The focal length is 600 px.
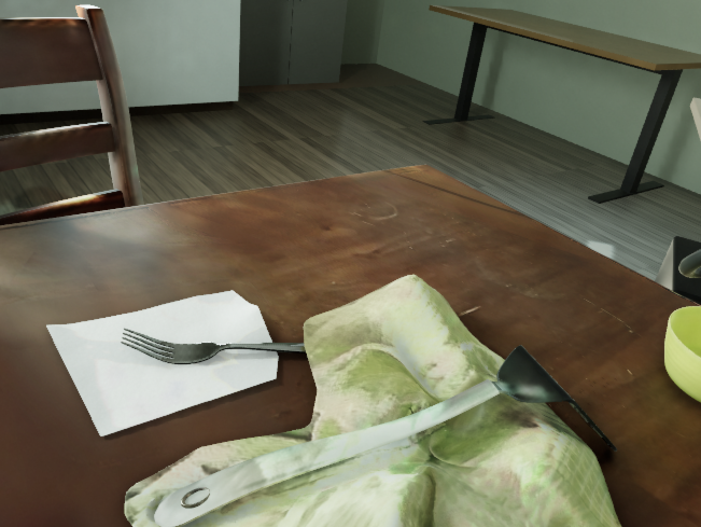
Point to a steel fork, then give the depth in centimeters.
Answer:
(210, 349), 50.8 centimeters

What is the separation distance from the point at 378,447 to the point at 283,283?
10.43 inches

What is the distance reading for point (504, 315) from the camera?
0.624 metres

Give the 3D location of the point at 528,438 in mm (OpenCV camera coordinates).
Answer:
(124, 121, 414)

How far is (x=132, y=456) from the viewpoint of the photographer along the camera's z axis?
41.2 cm

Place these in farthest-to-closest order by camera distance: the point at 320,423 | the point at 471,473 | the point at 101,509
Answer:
the point at 320,423 > the point at 471,473 > the point at 101,509

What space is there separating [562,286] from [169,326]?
0.438m

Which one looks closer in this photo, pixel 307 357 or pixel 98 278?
pixel 307 357

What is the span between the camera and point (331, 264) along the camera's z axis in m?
0.674

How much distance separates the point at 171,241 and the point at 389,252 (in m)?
0.250

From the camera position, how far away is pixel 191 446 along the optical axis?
1.393ft

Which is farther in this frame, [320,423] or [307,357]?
[307,357]

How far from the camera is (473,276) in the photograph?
0.689m

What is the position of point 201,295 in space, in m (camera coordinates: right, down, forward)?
(-0.144, 0.031, 0.584)

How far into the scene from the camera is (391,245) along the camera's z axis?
734 mm

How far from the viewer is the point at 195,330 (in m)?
0.539

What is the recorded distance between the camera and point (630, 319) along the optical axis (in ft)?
2.119

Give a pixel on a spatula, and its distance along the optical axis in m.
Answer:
(235,485), 0.371 m

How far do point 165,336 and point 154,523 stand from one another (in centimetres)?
19.4
